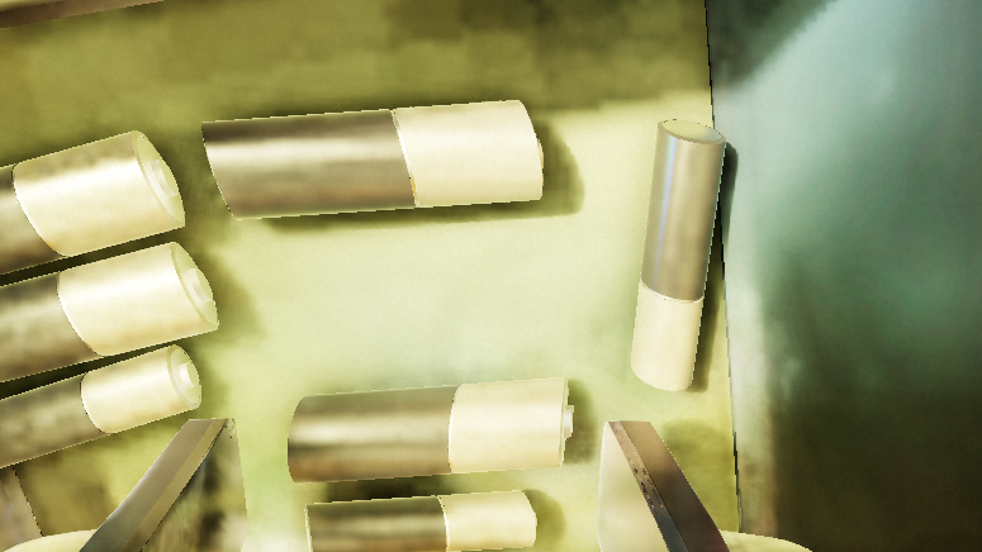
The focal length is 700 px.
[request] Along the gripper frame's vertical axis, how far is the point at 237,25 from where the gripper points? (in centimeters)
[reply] Move the gripper 6.7 centimeters up.
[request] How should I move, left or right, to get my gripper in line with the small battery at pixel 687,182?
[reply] Right, as far as I can tell.
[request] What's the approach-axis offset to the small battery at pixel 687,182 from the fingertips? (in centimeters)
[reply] Around 0.8 centimeters forward.
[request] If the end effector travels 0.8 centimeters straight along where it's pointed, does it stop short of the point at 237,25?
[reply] yes
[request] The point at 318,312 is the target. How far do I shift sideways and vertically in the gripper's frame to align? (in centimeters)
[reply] You'd move 1.9 centimeters left and 2.0 centimeters up.
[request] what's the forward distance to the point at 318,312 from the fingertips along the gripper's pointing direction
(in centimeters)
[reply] 1.9 centimeters ahead.
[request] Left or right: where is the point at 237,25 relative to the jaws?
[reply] Left for the point at 237,25.
